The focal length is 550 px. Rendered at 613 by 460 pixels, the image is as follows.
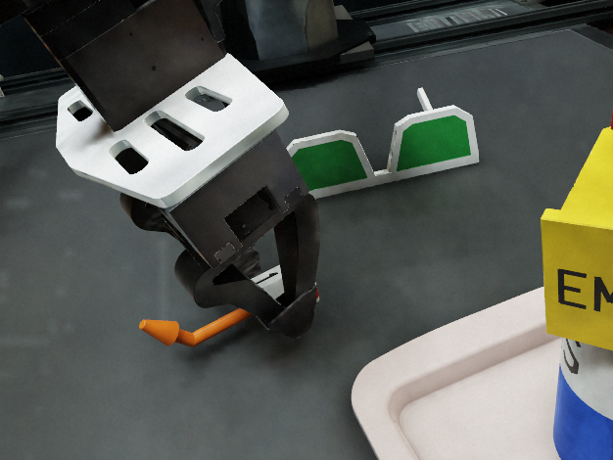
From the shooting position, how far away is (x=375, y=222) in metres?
0.325

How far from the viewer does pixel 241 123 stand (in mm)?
146

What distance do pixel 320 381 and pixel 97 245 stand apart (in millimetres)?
200

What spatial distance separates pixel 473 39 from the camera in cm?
59.9

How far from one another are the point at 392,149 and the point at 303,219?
17.5 centimetres

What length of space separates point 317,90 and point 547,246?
17.94 inches

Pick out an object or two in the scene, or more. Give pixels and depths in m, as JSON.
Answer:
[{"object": "nozzle", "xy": [171, 331], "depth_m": 0.232}, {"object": "glasses", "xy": [411, 145], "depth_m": 0.351}]

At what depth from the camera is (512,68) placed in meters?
0.512

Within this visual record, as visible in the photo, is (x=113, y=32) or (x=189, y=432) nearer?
(x=113, y=32)

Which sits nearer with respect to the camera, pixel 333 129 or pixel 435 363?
pixel 435 363

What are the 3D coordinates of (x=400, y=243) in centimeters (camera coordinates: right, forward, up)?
(5.1, 30.2, -0.7)

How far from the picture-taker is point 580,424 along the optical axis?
159mm

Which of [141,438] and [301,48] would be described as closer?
[141,438]

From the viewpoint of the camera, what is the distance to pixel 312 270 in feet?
0.700

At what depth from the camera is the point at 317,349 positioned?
244mm

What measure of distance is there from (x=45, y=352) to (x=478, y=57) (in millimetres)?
477

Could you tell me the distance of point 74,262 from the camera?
345mm

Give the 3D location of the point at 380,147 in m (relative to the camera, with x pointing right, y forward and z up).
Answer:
(0.055, 0.413, 0.062)
